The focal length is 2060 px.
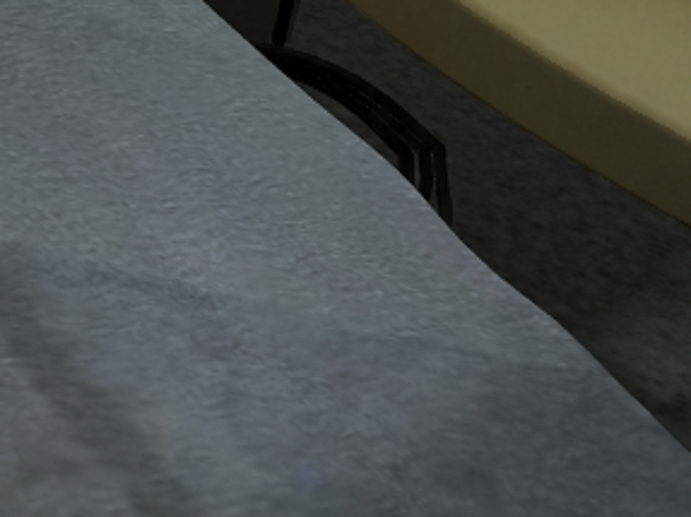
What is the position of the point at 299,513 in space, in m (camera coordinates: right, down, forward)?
(-0.009, 0.049, 0.402)

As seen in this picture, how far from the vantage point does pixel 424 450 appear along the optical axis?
0.430 m

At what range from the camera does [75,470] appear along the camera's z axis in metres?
0.394

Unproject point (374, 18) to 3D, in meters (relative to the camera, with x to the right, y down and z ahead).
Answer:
(0.010, -0.084, 0.721)

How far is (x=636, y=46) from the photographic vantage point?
690 millimetres

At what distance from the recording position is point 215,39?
56.5cm

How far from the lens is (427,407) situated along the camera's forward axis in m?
0.444

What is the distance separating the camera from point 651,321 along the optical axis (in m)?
1.948

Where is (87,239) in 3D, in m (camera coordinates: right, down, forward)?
(-0.058, -0.004, 0.463)

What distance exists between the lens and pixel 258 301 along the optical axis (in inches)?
18.16

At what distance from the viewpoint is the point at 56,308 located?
1.439 ft

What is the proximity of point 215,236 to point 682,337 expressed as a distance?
150.0 cm

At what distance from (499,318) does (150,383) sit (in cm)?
9.6

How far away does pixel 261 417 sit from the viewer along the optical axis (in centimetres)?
42.5
